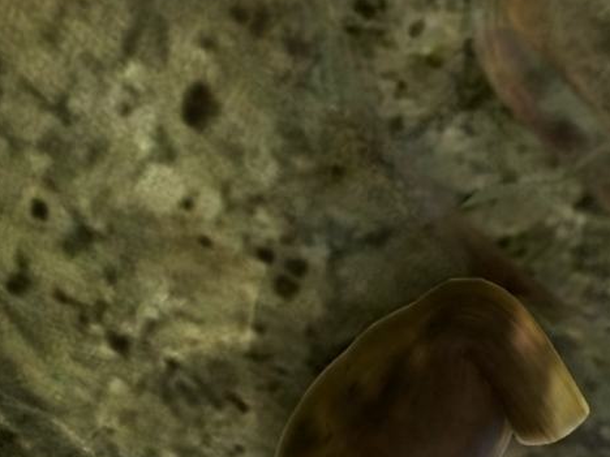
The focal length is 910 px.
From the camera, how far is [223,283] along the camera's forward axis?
0.643 ft

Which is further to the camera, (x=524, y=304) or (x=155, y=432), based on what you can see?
(x=155, y=432)

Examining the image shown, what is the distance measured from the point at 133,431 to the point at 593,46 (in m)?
0.141

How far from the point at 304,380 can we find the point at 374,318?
0.081 ft

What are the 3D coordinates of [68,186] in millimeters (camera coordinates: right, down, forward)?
(-51, -9, 198)

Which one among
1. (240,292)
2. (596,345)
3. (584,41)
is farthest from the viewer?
(240,292)

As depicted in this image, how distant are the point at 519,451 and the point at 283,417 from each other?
0.175 feet

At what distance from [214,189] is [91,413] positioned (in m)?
0.074

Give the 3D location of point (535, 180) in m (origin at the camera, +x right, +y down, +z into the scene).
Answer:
(0.042, -0.009, 0.164)

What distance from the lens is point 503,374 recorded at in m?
0.151

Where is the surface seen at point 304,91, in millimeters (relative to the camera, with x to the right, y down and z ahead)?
(0, -26, 171)

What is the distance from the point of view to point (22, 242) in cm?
20.8

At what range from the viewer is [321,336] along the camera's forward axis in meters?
0.194

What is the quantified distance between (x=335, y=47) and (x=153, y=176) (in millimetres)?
49

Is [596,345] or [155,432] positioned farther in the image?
[155,432]

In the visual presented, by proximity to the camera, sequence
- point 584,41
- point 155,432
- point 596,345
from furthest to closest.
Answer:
point 155,432 → point 596,345 → point 584,41

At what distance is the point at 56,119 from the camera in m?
0.191

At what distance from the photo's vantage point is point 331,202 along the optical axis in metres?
0.179

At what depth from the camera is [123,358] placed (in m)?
0.214

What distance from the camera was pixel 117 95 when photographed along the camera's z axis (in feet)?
0.604

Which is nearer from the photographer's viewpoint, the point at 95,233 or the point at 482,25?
the point at 482,25

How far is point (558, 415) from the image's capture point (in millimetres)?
152

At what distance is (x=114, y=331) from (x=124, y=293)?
0.037 ft
